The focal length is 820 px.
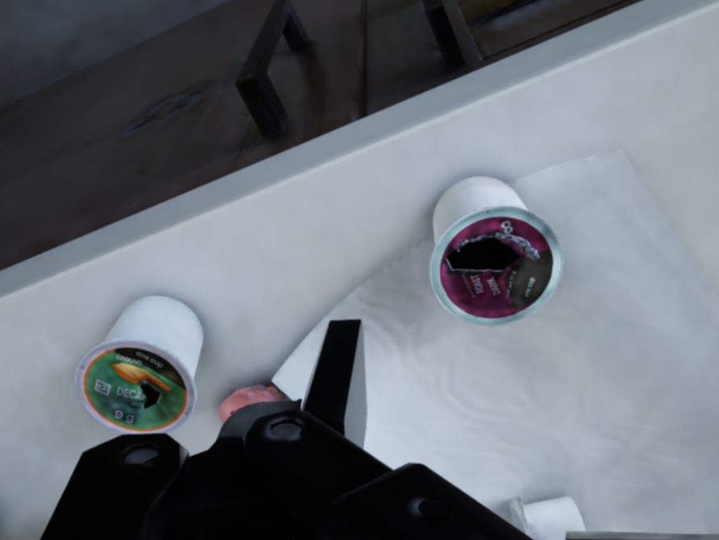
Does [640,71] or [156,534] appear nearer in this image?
[156,534]

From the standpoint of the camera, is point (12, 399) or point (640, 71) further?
point (12, 399)

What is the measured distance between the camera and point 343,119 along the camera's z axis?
1.362ft

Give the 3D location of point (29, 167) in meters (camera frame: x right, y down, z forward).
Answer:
(-0.271, -0.085, 0.672)

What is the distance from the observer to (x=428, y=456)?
400 millimetres

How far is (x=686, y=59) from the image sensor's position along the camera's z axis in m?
0.31

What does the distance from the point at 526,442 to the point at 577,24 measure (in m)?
0.20

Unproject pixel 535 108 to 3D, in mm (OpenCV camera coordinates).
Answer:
(70, -64, 324)

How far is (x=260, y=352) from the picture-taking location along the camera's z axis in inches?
15.09

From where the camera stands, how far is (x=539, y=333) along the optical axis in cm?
37.4

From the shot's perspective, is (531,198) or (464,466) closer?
(531,198)

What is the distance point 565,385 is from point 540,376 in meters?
0.01

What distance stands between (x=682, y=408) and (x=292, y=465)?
337 mm

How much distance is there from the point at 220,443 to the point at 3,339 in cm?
30.1

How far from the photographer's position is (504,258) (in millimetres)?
310

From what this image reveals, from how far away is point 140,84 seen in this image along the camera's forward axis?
78.5 centimetres

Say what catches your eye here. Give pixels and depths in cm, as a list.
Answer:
- small white container (158, 395): 34.7 cm

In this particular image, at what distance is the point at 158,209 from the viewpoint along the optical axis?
1.254ft
